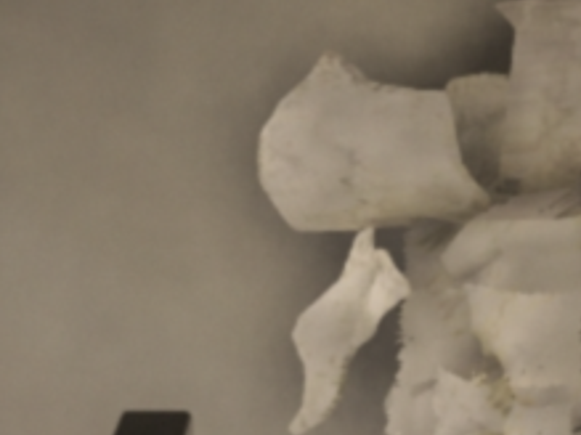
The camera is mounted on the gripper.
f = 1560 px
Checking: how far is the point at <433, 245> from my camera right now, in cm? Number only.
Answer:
20.4
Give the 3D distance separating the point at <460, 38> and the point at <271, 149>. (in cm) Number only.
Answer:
3.4
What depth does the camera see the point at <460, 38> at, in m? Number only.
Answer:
0.207
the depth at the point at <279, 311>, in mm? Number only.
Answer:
224
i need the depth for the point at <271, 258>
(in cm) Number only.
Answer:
22.1
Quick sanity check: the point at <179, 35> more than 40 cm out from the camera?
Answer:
no
